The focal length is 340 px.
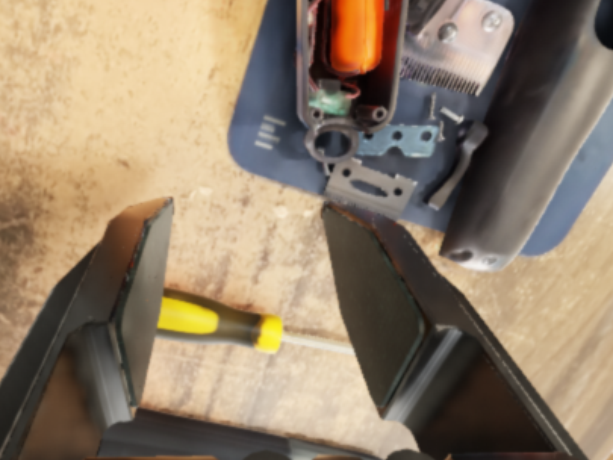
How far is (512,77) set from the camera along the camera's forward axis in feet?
0.54

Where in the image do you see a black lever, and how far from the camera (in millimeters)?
[465, 144], 172 millimeters

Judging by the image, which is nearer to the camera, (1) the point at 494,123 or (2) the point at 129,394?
(2) the point at 129,394

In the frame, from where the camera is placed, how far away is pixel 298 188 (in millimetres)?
170

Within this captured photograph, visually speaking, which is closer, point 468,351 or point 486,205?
point 468,351

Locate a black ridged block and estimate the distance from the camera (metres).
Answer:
(421,9), 0.143 metres

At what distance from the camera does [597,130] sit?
19.1 cm

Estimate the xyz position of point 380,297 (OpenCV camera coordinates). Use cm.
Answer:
(1.2, 1.2, 7.2)

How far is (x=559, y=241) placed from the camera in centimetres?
21.2

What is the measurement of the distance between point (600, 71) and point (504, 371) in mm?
154

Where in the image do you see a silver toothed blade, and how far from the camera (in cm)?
(426, 52), 15.6 cm

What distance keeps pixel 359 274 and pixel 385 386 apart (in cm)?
2.2

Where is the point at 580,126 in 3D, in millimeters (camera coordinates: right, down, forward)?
(106, -45, 164)

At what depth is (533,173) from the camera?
0.17 m

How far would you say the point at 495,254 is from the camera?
186 mm

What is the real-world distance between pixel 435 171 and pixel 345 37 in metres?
0.08

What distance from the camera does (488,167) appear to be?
0.18 metres

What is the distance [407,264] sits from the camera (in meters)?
0.07

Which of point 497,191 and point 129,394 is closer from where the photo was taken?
point 129,394

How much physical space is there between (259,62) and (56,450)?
0.15m
